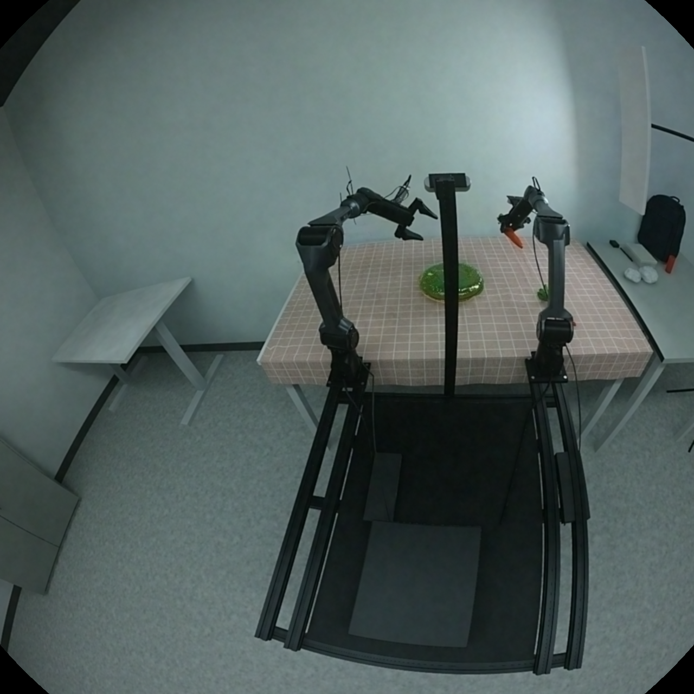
**Estimate how far from the lens pixel (358,317) is.
(1) 0.78 m
(2) 1.13 m**
2

**What depth does the camera see the black backpack seen at (654,225) at?
(1) 0.53 m
(2) 0.93 m
(3) 0.30 m**
2

**If I'm looking through this camera, how far away is pixel (602,212)?
(1) 1.11 m
(2) 0.11 m
(3) 0.51 m
(4) 0.24 m**
1

**Is the black box seen at (413,584) more in the foreground than pixel (317,206)?
(1) Yes
(2) No**
1

**between pixel (229,374) and pixel (262,553) which is further from camera
(1) pixel (262,553)
(2) pixel (229,374)**
2

